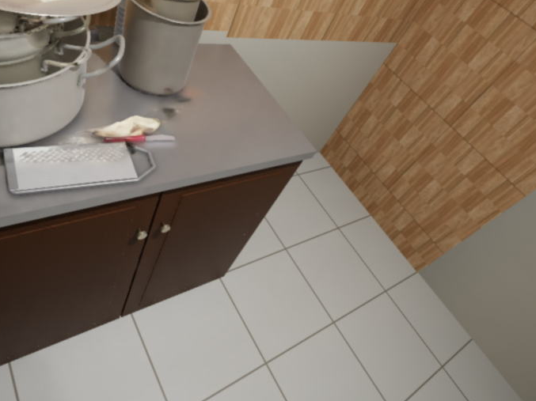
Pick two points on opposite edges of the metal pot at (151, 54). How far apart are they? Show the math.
Physical size ≈ 17.7 cm
Edges: (122, 31), (195, 51)
Apparent size = √((195 - 122)² + (51 - 31)²) = 76 px
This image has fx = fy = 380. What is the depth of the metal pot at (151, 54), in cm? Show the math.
Depth = focal length · physical size / apparent size = 380 · 17.7 / 76 = 88.5 cm
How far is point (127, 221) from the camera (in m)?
0.902
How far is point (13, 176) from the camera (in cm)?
70.0
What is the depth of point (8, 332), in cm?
103.2
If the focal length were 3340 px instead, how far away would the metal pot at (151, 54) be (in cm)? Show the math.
Depth = focal length · physical size / apparent size = 3340 · 17.7 / 76 = 777.9 cm
